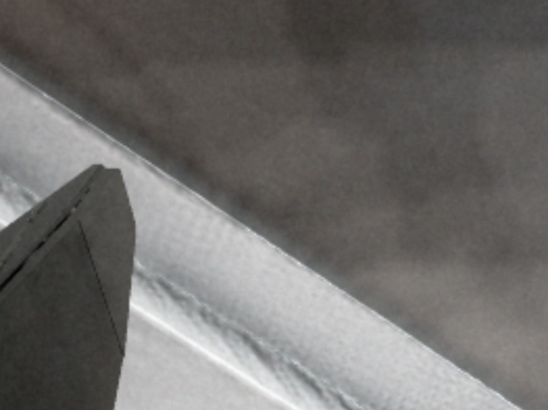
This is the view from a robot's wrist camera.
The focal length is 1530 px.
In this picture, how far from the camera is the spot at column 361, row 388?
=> Maybe 305 mm.
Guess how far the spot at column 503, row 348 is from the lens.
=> 299 mm or so.
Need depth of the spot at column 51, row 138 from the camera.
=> Estimated at 287 mm.
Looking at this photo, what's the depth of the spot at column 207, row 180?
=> Roughly 290 mm.
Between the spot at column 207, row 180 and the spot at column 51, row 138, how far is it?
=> Close to 30 mm.
